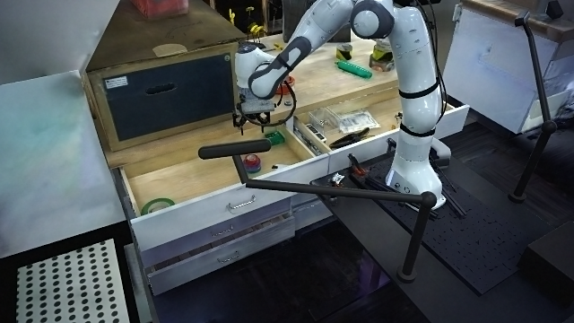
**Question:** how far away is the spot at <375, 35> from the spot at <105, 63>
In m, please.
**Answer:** 0.89 meters

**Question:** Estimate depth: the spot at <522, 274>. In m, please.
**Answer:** 1.22 meters

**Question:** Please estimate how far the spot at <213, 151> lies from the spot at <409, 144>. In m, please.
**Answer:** 0.69 meters

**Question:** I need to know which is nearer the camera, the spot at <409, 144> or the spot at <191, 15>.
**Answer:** The spot at <409, 144>

